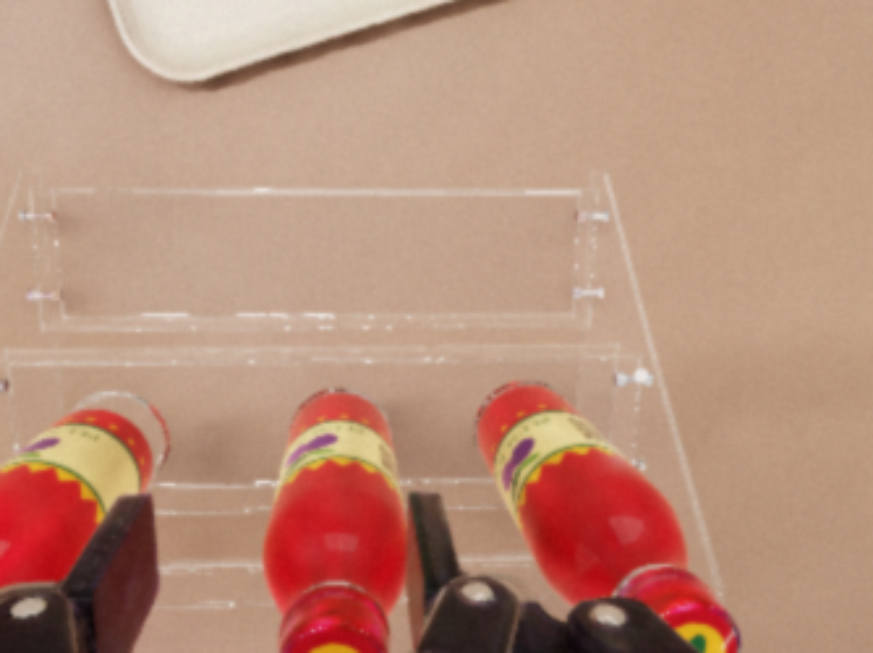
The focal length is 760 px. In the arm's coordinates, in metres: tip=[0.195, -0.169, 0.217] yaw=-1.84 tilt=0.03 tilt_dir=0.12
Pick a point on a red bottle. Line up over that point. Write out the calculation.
Red bottle: at (531, 442)
Spot straight below the gripper: (321, 326)
Offset right in the picture ≈ 0.084 m
Offset up in the picture ≈ -0.022 m
Picture right, in the arm's axes = (cos(yaw), sin(yaw)) = (cos(-1.84), sin(-1.84)) = (-0.266, -0.964)
Picture up, in the arm's axes = (-sin(yaw), cos(yaw)) = (0.964, -0.266)
Move = offset right × picture right + offset up × picture up = 0.084 × (-0.266, -0.964) + (-0.022) × (0.964, -0.266) = (-0.044, -0.075) m
Goal = tip + move = (0.195, -0.169) + (-0.044, -0.075) = (0.151, -0.244) m
Distance to move = √((-0.044)² + (-0.075)²) = 0.087 m
Lined up to begin with (within 0.02 m)? 0.087 ≥ 0.02, so no
